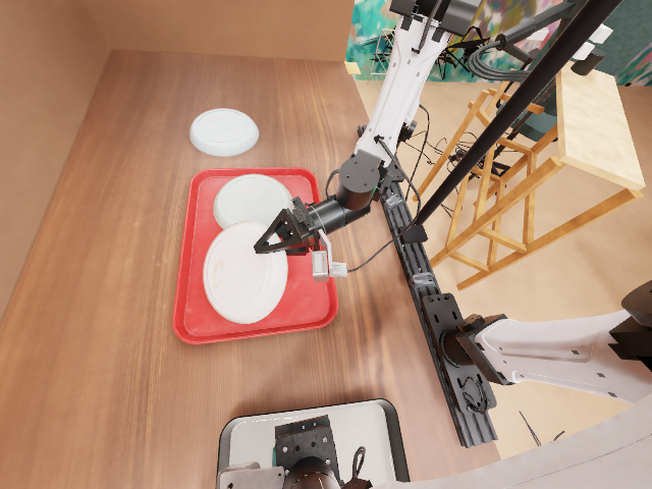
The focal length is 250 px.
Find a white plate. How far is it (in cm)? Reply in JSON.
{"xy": [233, 275], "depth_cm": 43.3}
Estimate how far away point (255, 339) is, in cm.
46.0
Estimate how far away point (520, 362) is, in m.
0.264
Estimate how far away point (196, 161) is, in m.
0.641
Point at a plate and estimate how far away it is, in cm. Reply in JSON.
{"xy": [205, 132], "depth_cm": 66.3}
